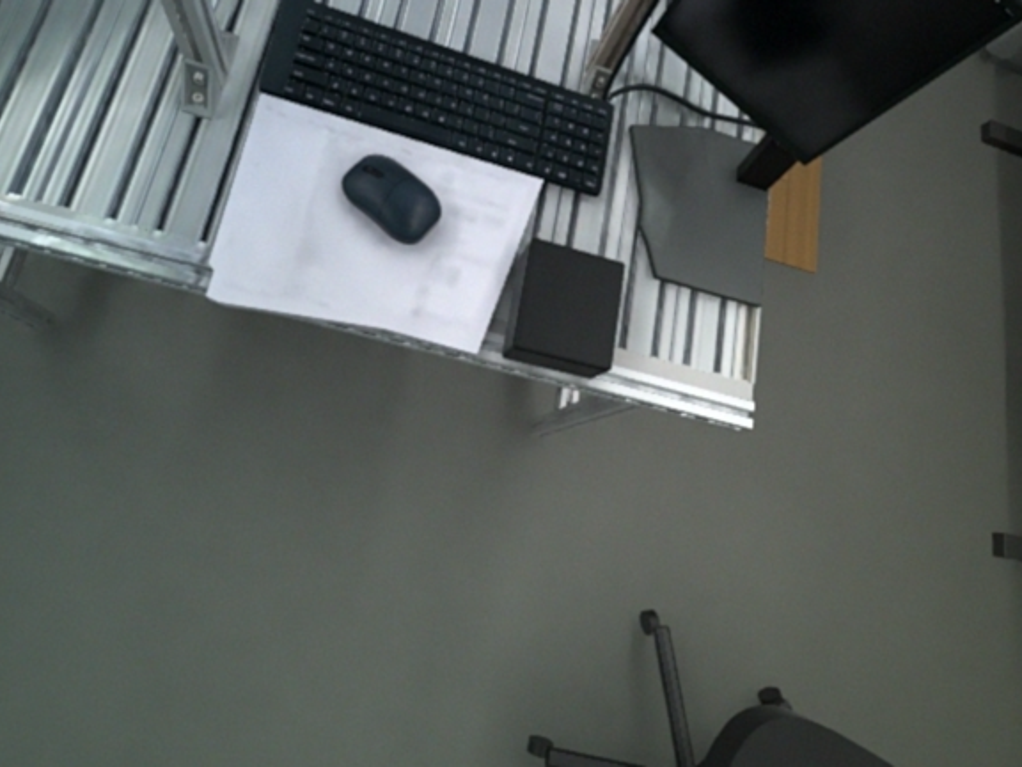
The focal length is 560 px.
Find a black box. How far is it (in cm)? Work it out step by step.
Position in the image: (570, 311)
Edge pixels: (554, 370), (576, 248)
Span in pixels = √((576 − 554)² + (370 − 248)²) = 124 px
Physical span ≈ 12.6 cm
Depth = focal length × physical span ÷ span in pixels = 560 × 12.6 ÷ 124 = 56.9 cm
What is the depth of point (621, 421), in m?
1.42
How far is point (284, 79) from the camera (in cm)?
56.5
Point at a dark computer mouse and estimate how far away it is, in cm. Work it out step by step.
Position in the image: (387, 181)
Edge pixels: (355, 163), (430, 230)
Span in pixels = √((430 − 355)² + (230 − 163)²) = 101 px
Physical span ≈ 10.0 cm
Depth = focal length × physical span ÷ span in pixels = 560 × 10.0 ÷ 101 = 55.4 cm
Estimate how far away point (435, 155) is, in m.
0.59
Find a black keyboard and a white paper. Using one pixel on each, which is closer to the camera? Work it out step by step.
Black keyboard: pixel (462, 118), depth ≈ 60.4 cm
White paper: pixel (274, 203), depth ≈ 54.1 cm
Depths: 54.1 < 60.4
Closer: white paper
